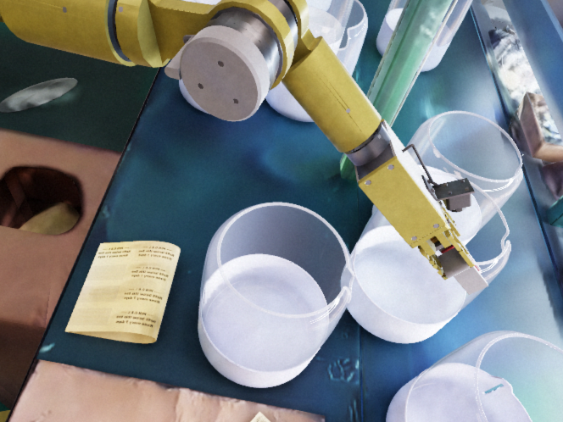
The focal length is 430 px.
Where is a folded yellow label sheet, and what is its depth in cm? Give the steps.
Location: (142, 284)
Edges: (110, 338), (136, 241)
Size in the image = √((136 - 110)² + (338 - 241)²) = 100 px
Real size ≈ 14.9 cm
Distance = focal length × real size / size in the image = 430 × 14.9 / 100 = 64.1 cm
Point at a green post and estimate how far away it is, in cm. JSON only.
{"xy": [403, 50], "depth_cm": 61.8}
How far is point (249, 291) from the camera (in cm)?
65.5
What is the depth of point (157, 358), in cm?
58.1
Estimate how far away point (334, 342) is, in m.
0.640
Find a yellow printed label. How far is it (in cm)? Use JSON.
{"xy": [86, 295], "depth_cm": 60.3}
